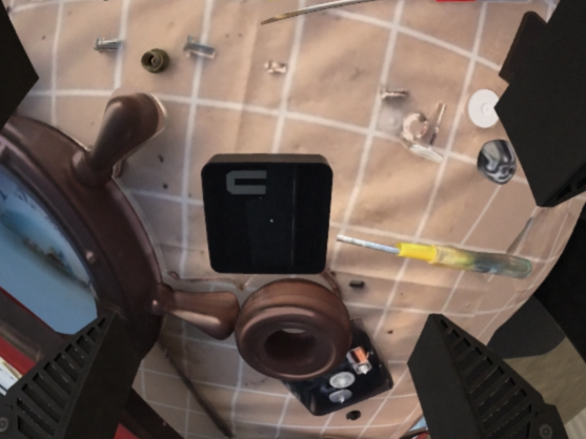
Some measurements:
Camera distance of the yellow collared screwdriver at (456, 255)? Around 157 millimetres.
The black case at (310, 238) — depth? Around 163 millimetres.
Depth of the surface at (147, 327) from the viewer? Around 159 millimetres.
